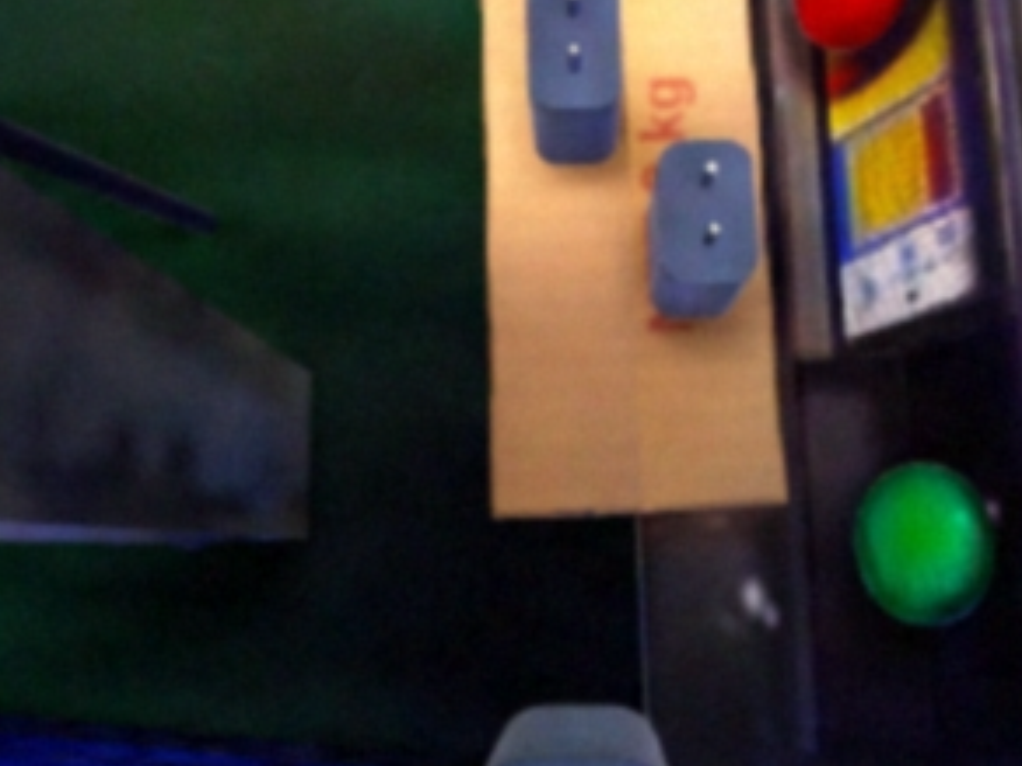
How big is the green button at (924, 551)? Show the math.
Actual size: about 3.8 cm
Edges: (924, 465), (924, 625)
Size in the image = 625 - 465 = 160 px
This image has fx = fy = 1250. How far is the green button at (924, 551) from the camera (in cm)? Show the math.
Depth = focal length * actual size / size in the image = 1250 * 3.8 / 160 = 29.7 cm
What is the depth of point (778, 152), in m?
0.352
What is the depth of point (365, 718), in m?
1.019
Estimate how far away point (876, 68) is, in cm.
33.1
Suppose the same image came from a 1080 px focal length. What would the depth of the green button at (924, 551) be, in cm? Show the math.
Depth = focal length * actual size / size in the image = 1080 * 3.8 / 160 = 25.6 cm
